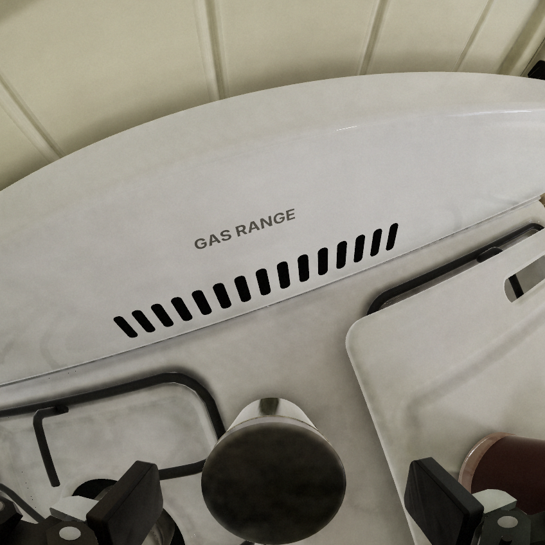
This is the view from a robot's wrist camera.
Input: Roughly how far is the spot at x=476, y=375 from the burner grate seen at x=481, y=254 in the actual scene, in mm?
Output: approx 105mm
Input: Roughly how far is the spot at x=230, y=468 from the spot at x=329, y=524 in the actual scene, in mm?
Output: approx 128mm
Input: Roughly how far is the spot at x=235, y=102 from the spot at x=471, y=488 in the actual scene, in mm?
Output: approx 209mm
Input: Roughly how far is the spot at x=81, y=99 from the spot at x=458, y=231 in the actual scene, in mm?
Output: approx 249mm
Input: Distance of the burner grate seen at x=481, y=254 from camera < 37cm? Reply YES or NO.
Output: YES
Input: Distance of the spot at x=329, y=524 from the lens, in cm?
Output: The depth is 14.3cm.
